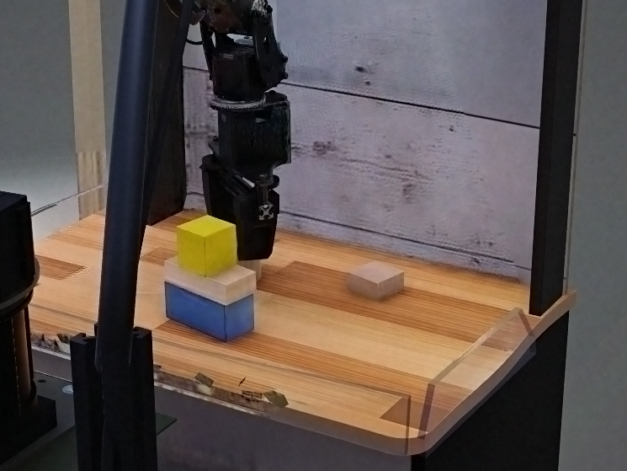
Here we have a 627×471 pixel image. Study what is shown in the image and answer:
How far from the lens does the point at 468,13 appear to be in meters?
1.015

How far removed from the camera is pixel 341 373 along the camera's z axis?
932mm

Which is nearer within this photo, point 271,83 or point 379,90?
point 271,83

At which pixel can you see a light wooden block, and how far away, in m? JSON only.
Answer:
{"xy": [230, 283], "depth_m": 0.956}

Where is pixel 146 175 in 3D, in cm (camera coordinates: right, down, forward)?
(-5.7, -2.1, 49.9)

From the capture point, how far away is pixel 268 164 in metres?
1.025

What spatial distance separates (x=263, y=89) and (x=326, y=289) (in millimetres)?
153

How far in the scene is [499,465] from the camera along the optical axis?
0.989 metres

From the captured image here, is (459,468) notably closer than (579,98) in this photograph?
Yes

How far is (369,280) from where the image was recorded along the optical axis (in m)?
1.032

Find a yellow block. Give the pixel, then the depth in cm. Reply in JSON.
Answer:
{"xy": [207, 251], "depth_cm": 95.6}

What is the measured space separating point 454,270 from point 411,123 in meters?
0.115

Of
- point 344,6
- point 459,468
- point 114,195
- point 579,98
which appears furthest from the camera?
point 344,6

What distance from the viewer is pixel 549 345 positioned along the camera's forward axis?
103.1 centimetres

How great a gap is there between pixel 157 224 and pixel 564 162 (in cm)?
35.0

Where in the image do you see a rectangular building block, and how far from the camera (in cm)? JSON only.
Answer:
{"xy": [182, 305], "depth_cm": 99.1}

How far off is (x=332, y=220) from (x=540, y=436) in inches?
9.10

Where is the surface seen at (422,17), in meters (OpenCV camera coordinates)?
(0.078, -0.156, 1.036)

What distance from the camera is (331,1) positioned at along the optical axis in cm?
107.0

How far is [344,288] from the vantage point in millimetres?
1055
